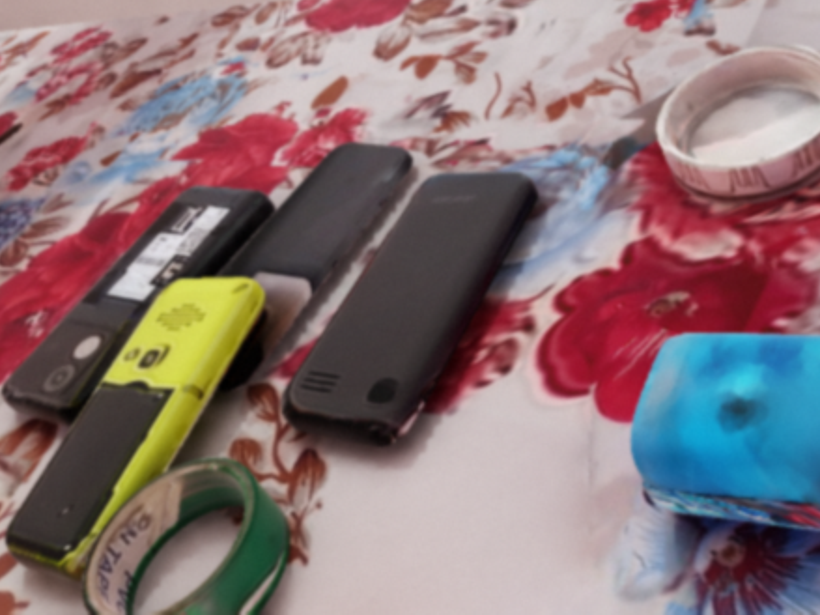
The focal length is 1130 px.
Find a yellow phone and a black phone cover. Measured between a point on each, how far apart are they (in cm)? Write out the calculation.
Yellow phone: pixel (111, 438), depth ≈ 33.9 cm
Black phone cover: pixel (346, 210), depth ≈ 40.4 cm
Offset in the image plane ≈ 8.9 cm
Depth offset = 40.4 − 33.9 = 6.5 cm
Total distance = √(offset in the image plane² + depth offset²) = √(8.9² + 6.5²) = 11.0 cm
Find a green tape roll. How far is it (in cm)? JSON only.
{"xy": [264, 563], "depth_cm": 29.0}
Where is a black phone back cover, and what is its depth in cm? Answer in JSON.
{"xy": [421, 294], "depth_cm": 34.9}
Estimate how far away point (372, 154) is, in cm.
42.8
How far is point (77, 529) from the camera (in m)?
0.32
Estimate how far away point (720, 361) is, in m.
0.26
